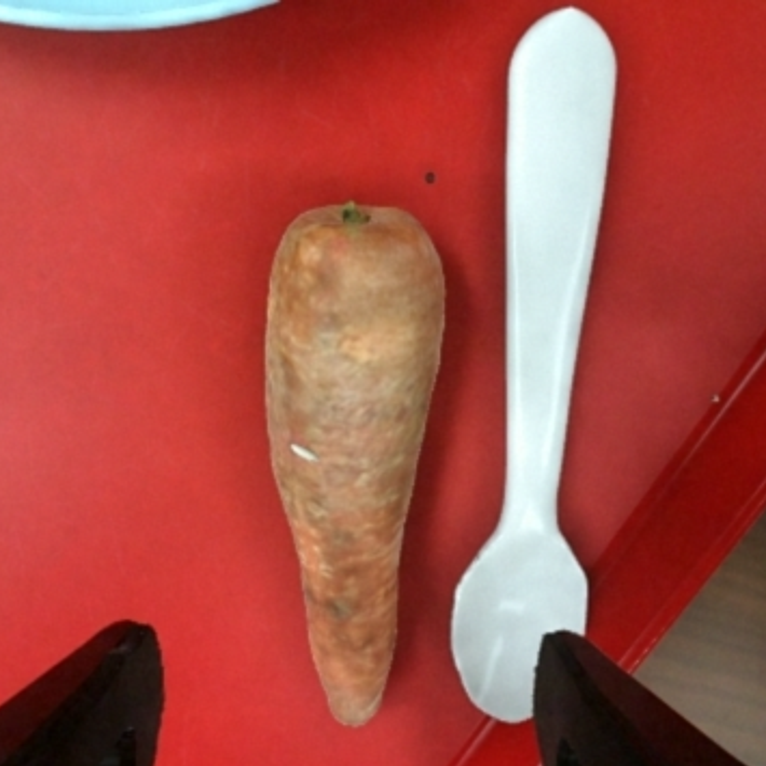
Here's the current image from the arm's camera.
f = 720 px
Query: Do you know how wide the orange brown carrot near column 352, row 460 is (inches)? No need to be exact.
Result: 1 in
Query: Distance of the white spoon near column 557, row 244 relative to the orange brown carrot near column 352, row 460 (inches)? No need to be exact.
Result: 2 in
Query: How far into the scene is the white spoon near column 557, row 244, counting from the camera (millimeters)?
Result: 143 mm
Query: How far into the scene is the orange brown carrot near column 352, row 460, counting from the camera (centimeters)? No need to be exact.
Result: 13 cm
